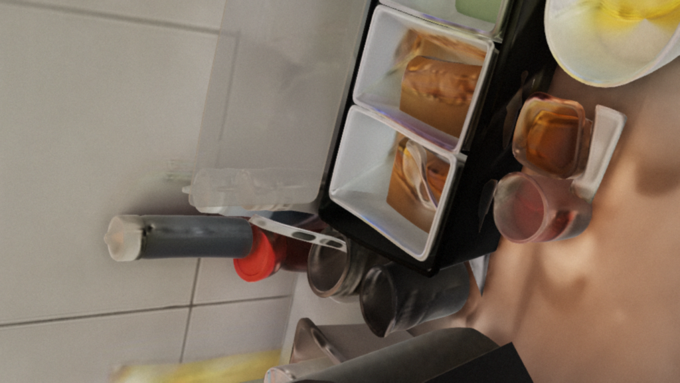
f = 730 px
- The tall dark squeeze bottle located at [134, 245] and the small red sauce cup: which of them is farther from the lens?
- The tall dark squeeze bottle.
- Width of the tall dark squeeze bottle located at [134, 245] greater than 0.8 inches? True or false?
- True.
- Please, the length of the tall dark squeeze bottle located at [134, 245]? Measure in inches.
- 5.9 inches.
